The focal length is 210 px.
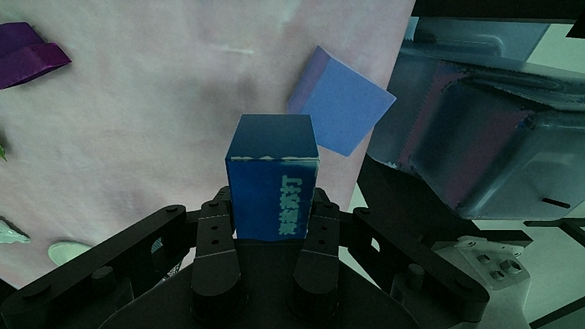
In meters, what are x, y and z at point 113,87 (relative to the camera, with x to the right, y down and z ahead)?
(-0.196, -0.085, 0.227)

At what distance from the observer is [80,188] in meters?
0.308

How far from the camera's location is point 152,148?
27.4 cm

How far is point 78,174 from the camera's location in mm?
293

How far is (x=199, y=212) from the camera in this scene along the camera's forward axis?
0.110 metres

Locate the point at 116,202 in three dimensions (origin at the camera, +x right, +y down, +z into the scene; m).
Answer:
(-0.279, 0.061, 0.328)

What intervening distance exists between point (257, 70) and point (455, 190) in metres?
0.374

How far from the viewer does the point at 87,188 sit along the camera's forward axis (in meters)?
0.309

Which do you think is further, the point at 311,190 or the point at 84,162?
the point at 84,162

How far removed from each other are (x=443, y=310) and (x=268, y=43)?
0.766 feet

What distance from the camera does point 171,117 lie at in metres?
0.251

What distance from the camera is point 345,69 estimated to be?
0.531 ft

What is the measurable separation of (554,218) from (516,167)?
0.186 meters

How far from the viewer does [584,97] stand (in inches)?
11.81

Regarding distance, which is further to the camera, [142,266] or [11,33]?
[11,33]

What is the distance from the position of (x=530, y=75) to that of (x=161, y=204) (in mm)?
615

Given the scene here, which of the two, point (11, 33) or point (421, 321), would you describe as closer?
point (421, 321)
